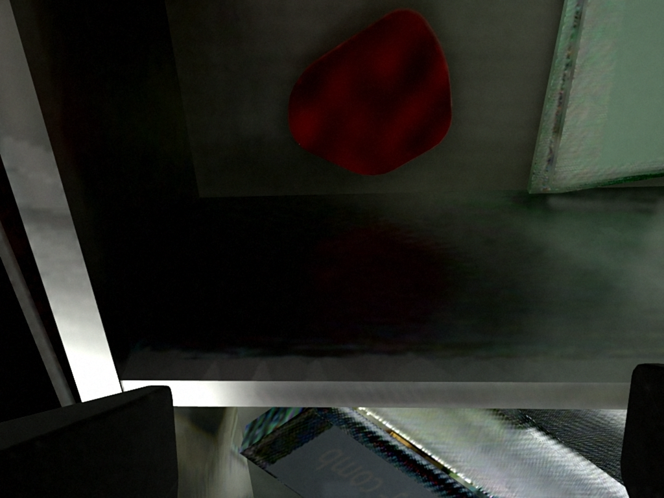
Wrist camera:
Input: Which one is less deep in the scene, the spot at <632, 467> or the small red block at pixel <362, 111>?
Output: the spot at <632, 467>
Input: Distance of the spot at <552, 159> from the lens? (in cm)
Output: 18.4 centimetres
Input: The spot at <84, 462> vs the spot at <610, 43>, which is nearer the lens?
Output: the spot at <84, 462>
